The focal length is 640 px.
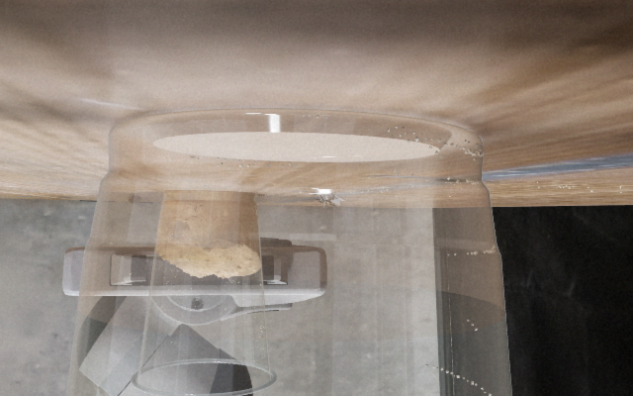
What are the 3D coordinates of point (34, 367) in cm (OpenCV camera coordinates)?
(-42.3, 25.4, 95.6)

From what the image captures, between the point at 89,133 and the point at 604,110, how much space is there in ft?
0.269

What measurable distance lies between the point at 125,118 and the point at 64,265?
41.5 cm

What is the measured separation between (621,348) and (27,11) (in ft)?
2.049

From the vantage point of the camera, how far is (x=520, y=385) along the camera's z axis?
77.0 cm

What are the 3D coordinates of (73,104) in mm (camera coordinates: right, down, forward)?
(-31, -12, 81)

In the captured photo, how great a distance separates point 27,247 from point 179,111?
0.967 metres

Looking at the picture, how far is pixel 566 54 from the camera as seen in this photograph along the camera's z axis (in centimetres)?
5.1

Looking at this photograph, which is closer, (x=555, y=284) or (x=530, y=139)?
(x=530, y=139)

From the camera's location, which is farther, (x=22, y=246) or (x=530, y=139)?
(x=22, y=246)

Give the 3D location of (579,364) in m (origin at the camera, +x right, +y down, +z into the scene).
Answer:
(0.267, 0.169, 0.648)

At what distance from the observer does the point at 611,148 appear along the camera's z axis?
0.383 ft

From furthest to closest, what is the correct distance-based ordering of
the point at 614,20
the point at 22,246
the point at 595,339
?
the point at 22,246 > the point at 595,339 > the point at 614,20

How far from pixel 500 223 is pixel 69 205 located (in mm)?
628

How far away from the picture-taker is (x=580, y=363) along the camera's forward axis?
646mm

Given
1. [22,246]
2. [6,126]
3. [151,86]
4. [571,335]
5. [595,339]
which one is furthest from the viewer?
[22,246]

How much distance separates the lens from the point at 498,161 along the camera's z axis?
0.151 meters

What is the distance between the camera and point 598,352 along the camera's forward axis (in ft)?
2.006

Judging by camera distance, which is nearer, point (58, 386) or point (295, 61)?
point (295, 61)

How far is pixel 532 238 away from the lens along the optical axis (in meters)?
0.739

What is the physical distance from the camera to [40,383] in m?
0.958

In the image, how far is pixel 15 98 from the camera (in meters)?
0.078

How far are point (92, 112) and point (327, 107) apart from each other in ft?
0.109
